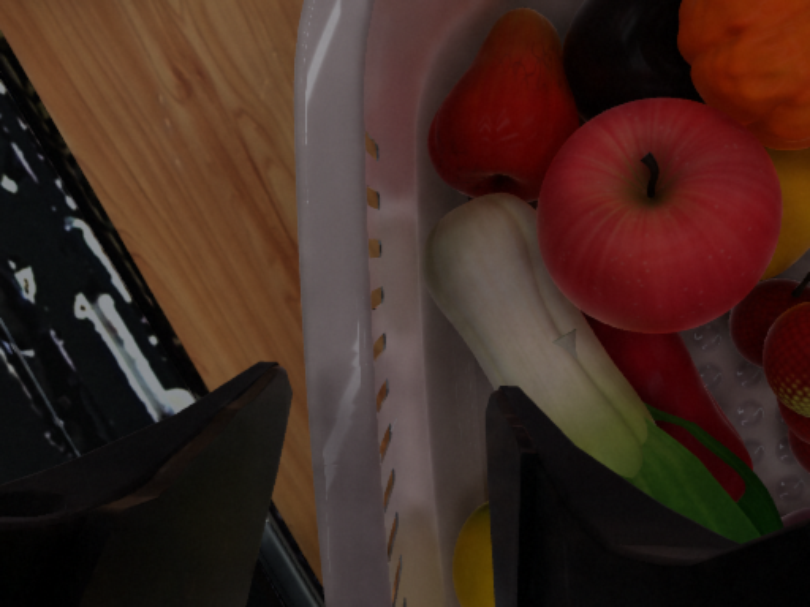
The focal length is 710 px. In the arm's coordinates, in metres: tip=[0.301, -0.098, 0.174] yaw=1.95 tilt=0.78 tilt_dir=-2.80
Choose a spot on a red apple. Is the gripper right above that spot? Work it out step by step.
Red apple: at (707, 211)
Where the gripper would land: (395, 320)
Offset right in the picture ~ 0.089 m
Offset up in the picture ~ 0.037 m
Picture right, in the arm's axes = (cos(yaw), sin(yaw)) = (cos(1.95), sin(1.95)) = (-0.370, 0.929)
Picture up, in the arm's axes = (-sin(yaw), cos(yaw)) = (-0.929, -0.370)
Move = offset right * picture right + offset up * picture up = 0.089 * (-0.370, 0.929) + 0.037 * (-0.929, -0.370) = (-0.067, 0.069) m
New position = tip + move = (0.301, -0.098) + (-0.067, 0.069) = (0.234, -0.029) m
Length of the move = sqrt((-0.067)**2 + 0.069**2) = 0.096 m
Lined up (within 0.02 m)? 0.096 >= 0.02, so no
